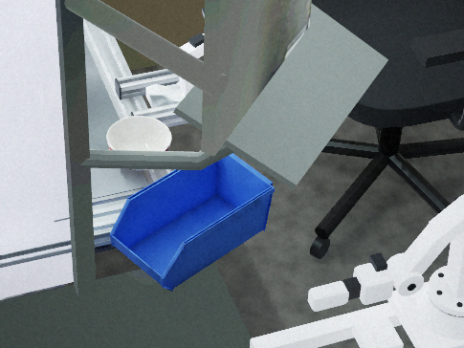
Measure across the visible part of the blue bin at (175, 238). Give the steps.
Real span ~ 26.3 cm
Edges: (129, 258), (259, 173)
Apparent span = sqrt((259 - 129)**2 + (258 - 173)**2) = 155 px
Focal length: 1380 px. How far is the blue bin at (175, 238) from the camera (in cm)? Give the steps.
Distance from the camera = focal length * real span / apparent span = 1380 * 26.3 / 155 = 234.2 cm
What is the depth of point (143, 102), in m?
2.595
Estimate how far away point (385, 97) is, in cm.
309.2
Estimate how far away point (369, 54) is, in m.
2.199
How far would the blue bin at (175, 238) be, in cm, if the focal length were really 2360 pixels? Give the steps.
Distance from the camera = focal length * real span / apparent span = 2360 * 26.3 / 155 = 400.4 cm
